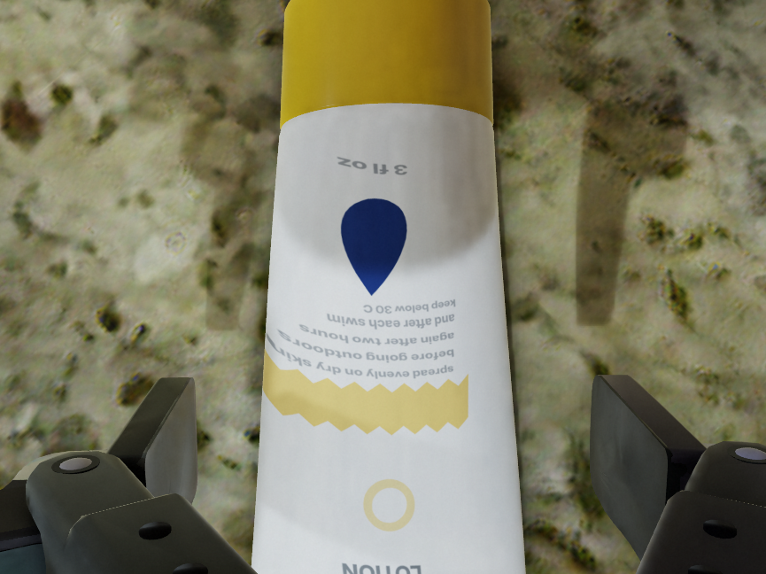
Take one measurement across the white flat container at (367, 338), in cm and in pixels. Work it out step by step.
Physical size: about 4.7 cm
Endpoints: (265, 338), (507, 338)
Size in the image = 507 - 265 = 242 px
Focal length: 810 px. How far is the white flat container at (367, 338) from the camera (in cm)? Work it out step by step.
Distance from the camera = focal length * physical size / size in the image = 810 * 4.7 / 242 = 15.7 cm
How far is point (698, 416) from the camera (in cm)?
17.2
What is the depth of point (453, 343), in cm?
15.2
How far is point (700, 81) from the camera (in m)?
0.185
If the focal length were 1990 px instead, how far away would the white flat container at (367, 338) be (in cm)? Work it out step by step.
Distance from the camera = focal length * physical size / size in the image = 1990 * 4.7 / 242 = 38.6 cm
